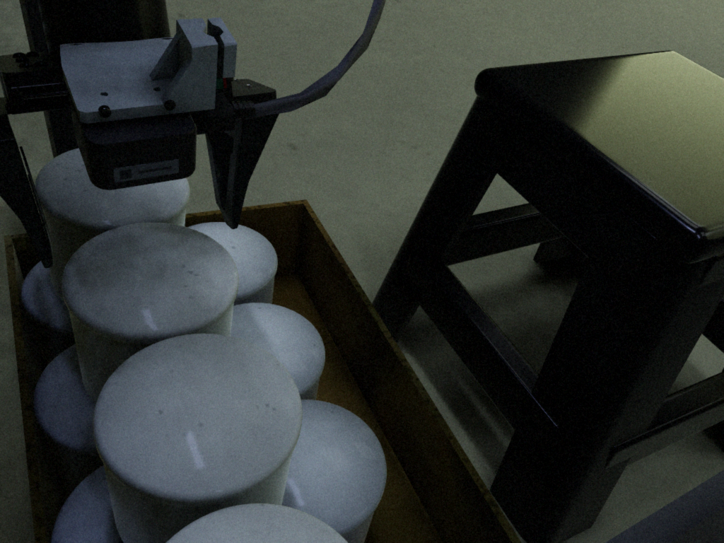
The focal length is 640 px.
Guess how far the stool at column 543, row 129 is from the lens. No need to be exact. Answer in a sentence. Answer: The camera depth at the stool at column 543, row 129 is 39 centimetres.
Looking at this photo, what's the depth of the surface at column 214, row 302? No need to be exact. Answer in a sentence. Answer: The camera depth at the surface at column 214, row 302 is 34 centimetres.
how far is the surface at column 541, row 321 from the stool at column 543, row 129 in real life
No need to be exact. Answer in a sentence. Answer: The surface at column 541, row 321 lies at a distance from the stool at column 543, row 129 of about 28 centimetres.
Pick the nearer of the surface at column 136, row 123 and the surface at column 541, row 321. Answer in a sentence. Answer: Comparing the surface at column 136, row 123 with the surface at column 541, row 321, the nearer to the camera is the surface at column 136, row 123.
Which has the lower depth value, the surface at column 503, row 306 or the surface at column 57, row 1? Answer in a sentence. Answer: In this photo, of the surface at column 503, row 306 and the surface at column 57, row 1, the one closer to the camera is the surface at column 57, row 1.
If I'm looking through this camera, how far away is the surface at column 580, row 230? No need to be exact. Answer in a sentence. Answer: Relative to the camera, the surface at column 580, row 230 sits at a depth of 38 centimetres.
